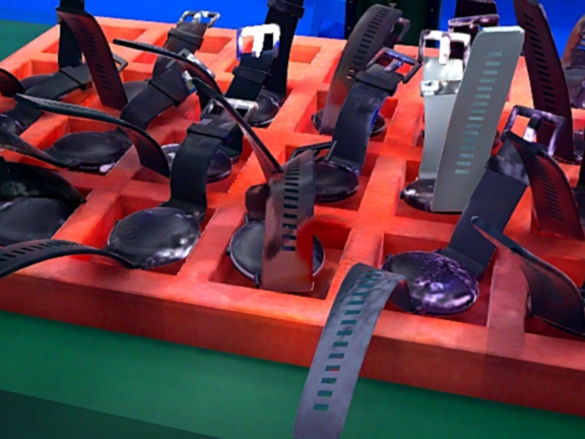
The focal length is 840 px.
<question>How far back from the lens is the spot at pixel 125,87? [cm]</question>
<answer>55.0 centimeters.</answer>
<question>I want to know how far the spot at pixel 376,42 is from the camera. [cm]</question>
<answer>52.1 centimeters.</answer>
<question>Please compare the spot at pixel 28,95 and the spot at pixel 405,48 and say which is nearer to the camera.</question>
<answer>The spot at pixel 28,95.</answer>
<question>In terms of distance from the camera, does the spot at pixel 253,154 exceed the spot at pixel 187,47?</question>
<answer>No.</answer>
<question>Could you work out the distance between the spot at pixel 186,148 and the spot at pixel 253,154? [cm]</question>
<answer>6.0 centimeters.</answer>
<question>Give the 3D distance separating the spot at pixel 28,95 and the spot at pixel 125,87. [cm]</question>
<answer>6.2 centimeters.</answer>
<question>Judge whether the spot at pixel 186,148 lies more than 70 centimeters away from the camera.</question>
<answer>No.</answer>
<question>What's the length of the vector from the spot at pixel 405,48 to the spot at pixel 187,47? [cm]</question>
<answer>16.1 centimeters.</answer>
